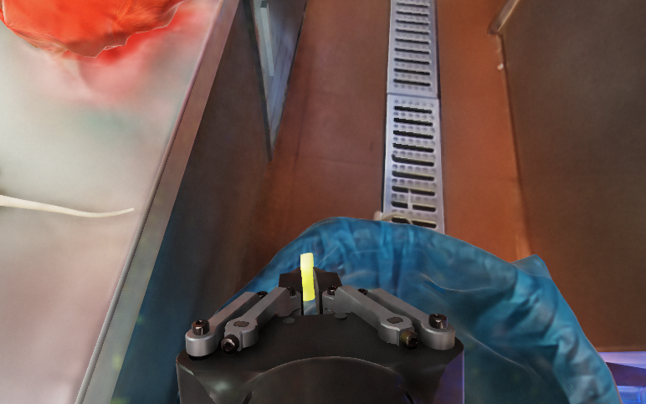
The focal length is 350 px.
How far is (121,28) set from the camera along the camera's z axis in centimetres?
28.6

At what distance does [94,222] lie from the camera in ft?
0.80

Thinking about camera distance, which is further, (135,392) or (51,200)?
(135,392)

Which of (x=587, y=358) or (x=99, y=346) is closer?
(x=99, y=346)

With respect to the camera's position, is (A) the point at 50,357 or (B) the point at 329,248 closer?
(A) the point at 50,357

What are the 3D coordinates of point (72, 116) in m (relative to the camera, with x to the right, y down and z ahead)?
(-0.218, -0.074, 0.278)

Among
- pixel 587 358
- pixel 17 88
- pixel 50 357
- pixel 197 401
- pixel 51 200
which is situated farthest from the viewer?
pixel 587 358

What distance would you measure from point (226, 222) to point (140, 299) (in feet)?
0.97

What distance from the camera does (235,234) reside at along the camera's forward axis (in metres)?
0.65

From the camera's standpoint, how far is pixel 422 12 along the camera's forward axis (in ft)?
5.18

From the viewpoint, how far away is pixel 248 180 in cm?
72.1

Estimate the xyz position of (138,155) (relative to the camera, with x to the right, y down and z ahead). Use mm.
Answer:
(-151, -38, 268)

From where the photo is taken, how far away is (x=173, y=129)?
0.921ft

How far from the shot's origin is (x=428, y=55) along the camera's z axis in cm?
146.2

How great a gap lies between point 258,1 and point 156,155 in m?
0.50

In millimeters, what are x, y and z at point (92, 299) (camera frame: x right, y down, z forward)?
(-157, 66, 221)

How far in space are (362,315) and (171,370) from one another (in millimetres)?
370

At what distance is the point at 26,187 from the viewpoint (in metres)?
0.25

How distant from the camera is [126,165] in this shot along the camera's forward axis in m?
0.26

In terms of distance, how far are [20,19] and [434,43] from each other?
1.53m

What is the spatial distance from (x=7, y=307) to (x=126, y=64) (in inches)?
8.72

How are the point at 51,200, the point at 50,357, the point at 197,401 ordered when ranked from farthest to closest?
the point at 51,200 > the point at 50,357 > the point at 197,401

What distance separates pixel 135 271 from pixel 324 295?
0.533ft
